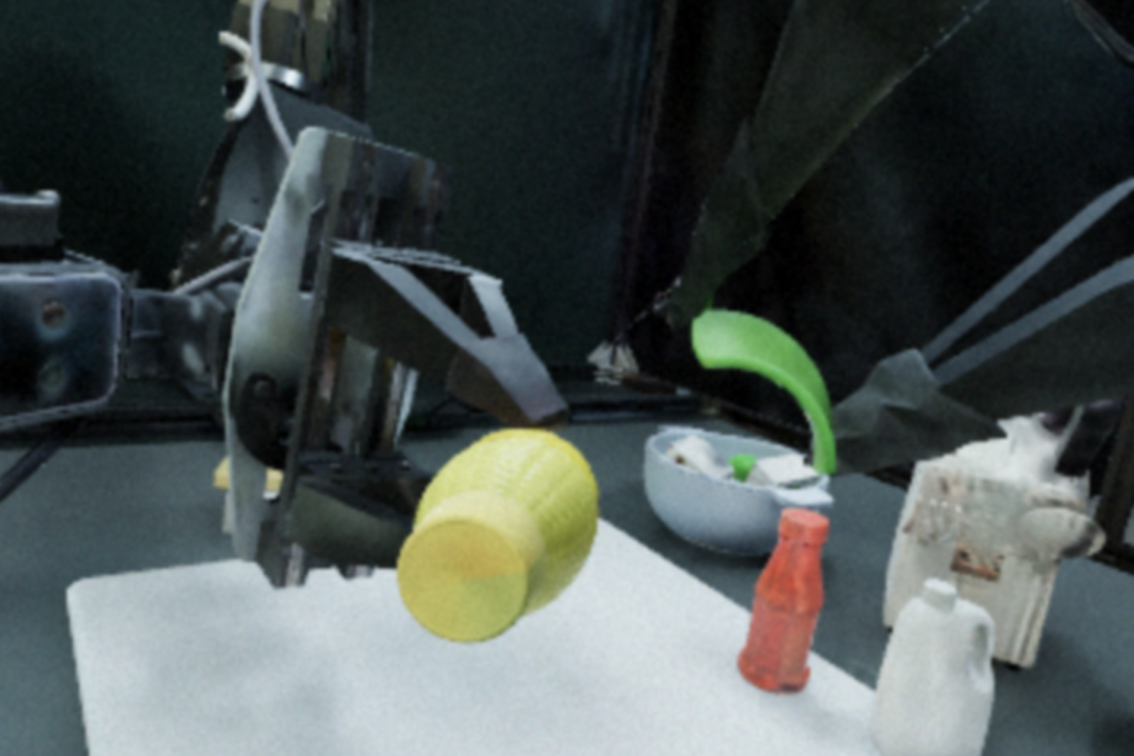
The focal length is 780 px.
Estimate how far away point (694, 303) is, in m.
0.135
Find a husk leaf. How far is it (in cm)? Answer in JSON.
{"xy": [767, 344], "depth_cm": 12.9}
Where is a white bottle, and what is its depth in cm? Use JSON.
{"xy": [938, 630], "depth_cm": 28.3}
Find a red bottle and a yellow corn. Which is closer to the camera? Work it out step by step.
Red bottle: at (786, 630), depth ≈ 32.1 cm
Yellow corn: at (490, 525), depth ≈ 14.4 cm
Comparison: 14.4 < 32.1
Answer: yellow corn
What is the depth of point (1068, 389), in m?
0.124
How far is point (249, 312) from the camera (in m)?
0.249
